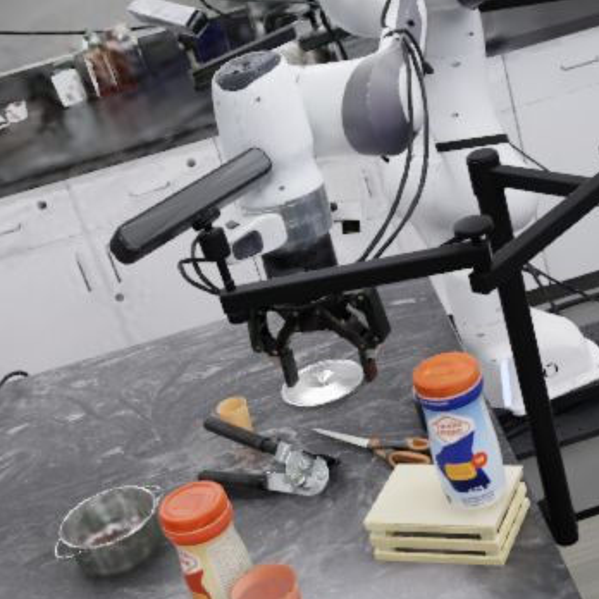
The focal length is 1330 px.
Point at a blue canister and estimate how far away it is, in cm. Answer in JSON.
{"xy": [460, 456], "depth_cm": 144.6}
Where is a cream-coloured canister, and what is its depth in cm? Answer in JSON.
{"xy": [200, 561], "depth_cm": 142.2}
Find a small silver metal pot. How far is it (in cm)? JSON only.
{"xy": [111, 536], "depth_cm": 170.5}
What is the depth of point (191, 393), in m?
1.987
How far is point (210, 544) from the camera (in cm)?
141.4
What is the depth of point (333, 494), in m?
1.681
